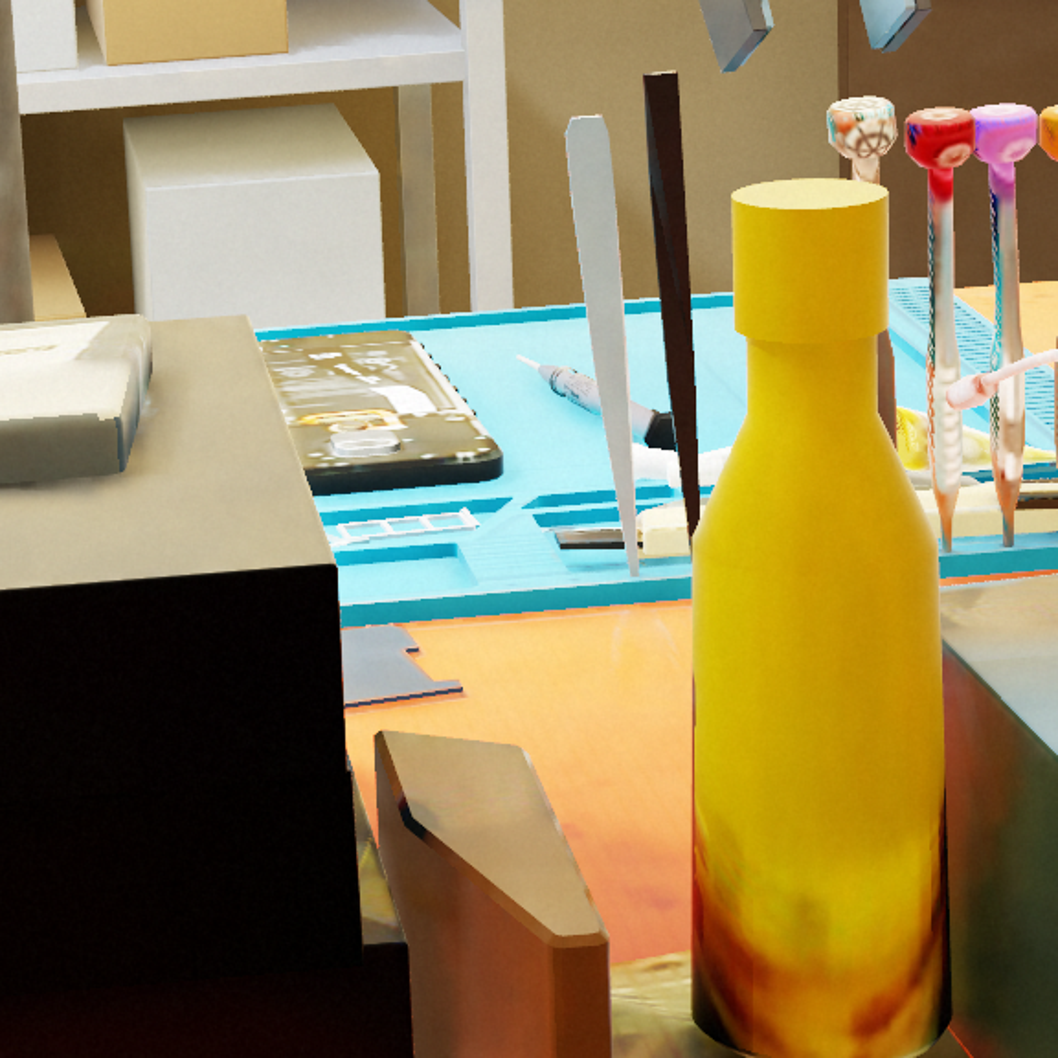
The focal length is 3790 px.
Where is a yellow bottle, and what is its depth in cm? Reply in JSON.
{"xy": [805, 467], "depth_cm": 63.9}
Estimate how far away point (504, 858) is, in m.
0.642
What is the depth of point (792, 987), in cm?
65.8
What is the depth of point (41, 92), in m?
2.977
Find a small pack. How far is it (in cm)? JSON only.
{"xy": [2, 427], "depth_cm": 68.2}
